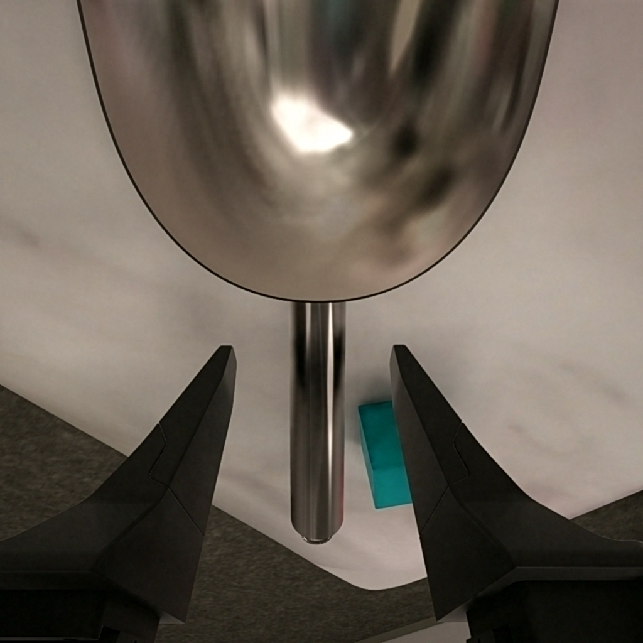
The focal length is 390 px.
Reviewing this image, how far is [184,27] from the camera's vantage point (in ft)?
0.35

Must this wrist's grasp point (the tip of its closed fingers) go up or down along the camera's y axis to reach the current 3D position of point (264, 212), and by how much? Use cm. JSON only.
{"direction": "up", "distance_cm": 4.7}

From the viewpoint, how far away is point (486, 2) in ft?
0.32

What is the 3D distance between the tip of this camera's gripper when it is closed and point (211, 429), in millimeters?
41

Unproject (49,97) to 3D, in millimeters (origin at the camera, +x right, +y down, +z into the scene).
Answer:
(-86, -71, 123)

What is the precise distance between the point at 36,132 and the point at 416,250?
129 millimetres

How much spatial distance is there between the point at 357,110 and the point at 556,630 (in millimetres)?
140

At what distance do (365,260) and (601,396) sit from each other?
215 mm

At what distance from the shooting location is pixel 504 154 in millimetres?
94

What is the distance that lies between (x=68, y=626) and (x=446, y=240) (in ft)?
0.37

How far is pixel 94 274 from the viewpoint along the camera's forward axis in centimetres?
16.0

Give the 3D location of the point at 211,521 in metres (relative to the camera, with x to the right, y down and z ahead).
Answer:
(-0.464, 0.847, 1.653)

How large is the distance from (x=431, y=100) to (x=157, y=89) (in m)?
0.08

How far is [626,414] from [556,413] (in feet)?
0.17

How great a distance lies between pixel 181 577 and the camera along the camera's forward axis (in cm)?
9.9

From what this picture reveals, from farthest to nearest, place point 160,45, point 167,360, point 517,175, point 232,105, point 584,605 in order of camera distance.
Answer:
point 167,360
point 517,175
point 232,105
point 160,45
point 584,605

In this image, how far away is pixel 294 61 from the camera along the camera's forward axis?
12.3cm

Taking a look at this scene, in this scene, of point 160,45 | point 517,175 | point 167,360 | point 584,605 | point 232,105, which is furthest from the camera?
point 167,360

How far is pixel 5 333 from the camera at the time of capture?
0.17m

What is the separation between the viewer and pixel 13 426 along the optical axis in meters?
1.20

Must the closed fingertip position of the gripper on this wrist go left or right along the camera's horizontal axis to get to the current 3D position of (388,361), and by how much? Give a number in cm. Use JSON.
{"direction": "right", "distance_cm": 3.8}

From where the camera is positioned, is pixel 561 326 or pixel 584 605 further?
pixel 561 326

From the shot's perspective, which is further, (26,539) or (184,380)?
(184,380)

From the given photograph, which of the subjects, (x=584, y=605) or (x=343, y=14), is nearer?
(x=584, y=605)

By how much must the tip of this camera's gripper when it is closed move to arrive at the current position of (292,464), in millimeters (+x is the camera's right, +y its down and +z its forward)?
(-7, 38, 3)

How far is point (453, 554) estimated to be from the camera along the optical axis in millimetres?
88

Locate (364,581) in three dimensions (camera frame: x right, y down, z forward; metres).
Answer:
(0.044, 0.264, 0.395)
